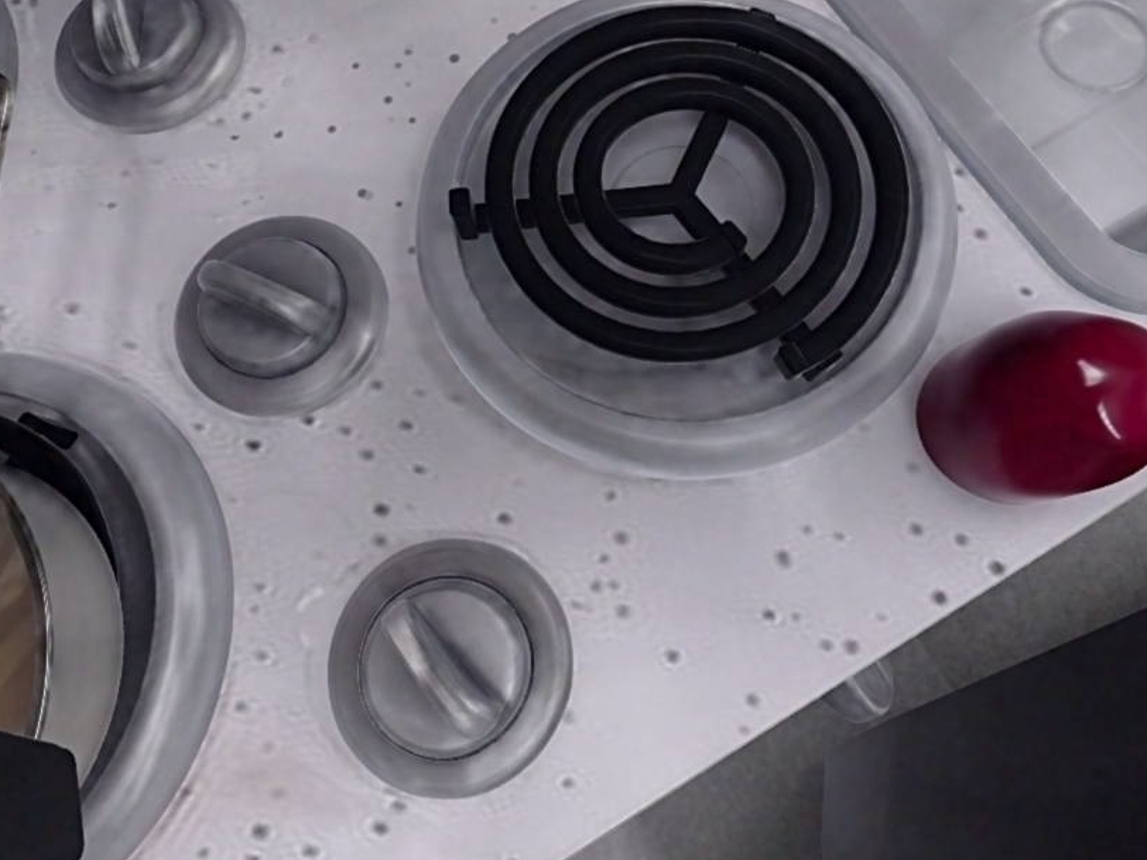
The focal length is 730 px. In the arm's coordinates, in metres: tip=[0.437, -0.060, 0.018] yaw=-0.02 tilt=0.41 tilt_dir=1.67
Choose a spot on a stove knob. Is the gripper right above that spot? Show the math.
Stove knob: at (427, 643)
Spot straight below the gripper: (536, 682)
Gap right in the image ≈ -0.020 m
Gap up in the image ≈ 0.009 m
Image right, in the arm's axes = (cos(yaw), sin(yaw)) = (cos(-0.02), sin(-0.02)) = (1.000, -0.020)
Image up, in the arm's axes = (-sin(yaw), cos(yaw)) = (0.020, 1.000)
Move = gap right × image right + gap up × image up = -0.020 × (1.000, -0.020) + 0.009 × (0.020, 1.000) = (-0.020, 0.009) m
New position = tip + move = (0.437, -0.060) + (-0.020, 0.009) = (0.417, -0.051) m
Length of the move = √((-0.020)² + 0.009²) = 0.022 m
Lined up (within 0.02 m)? 0.022 ≥ 0.02, so no
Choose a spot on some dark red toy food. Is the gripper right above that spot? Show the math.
Dark red toy food: at (1077, 410)
Spot straight below the gripper: (536, 682)
Gap right in the image ≈ 0.101 m
Gap up in the image ≈ 0.051 m
Image right, in the arm's axes = (cos(yaw), sin(yaw)) = (cos(-0.02), sin(-0.02)) = (1.000, -0.020)
Image up, in the arm's axes = (-sin(yaw), cos(yaw)) = (0.020, 1.000)
Move = gap right × image right + gap up × image up = 0.101 × (1.000, -0.020) + 0.051 × (0.020, 1.000) = (0.102, 0.049) m
New position = tip + move = (0.437, -0.060) + (0.102, 0.049) = (0.539, -0.011) m
Length of the move = √(0.102² + 0.049²) = 0.113 m
Lined up (within 0.02 m)? 0.113 ≥ 0.02, so no
